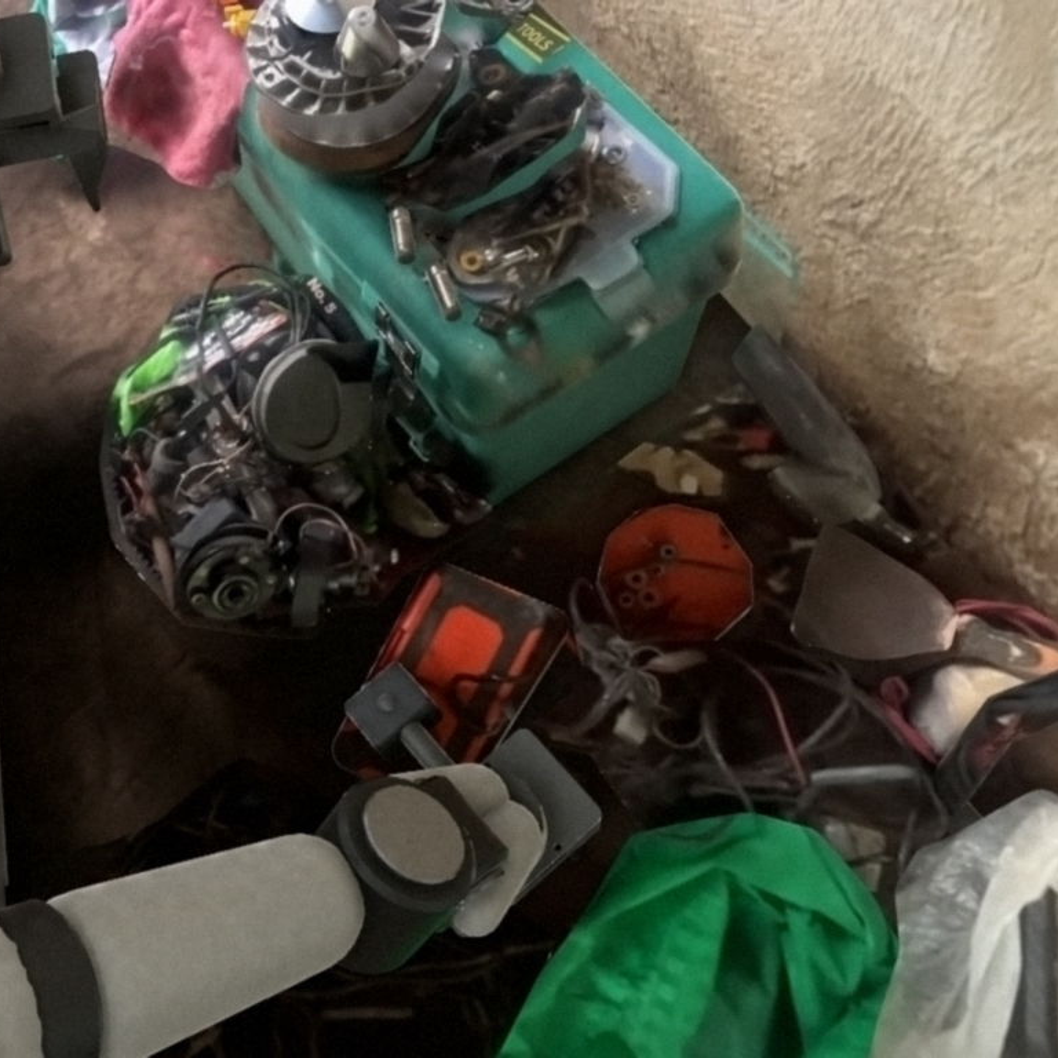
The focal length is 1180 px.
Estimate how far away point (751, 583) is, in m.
0.79
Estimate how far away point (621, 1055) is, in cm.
63.4
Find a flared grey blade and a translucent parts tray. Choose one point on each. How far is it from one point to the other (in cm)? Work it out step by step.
Flared grey blade: pixel (914, 619), depth ≈ 73.7 cm
Translucent parts tray: pixel (593, 240), depth ≈ 68.3 cm
Difference across the image ≈ 30.7 cm
Depth difference = 73.7 − 68.3 = 5.4 cm
Distance = √(difference across the image² + depth difference²) = √(30.7² + 5.4²) = 31.2 cm
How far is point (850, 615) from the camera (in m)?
0.74
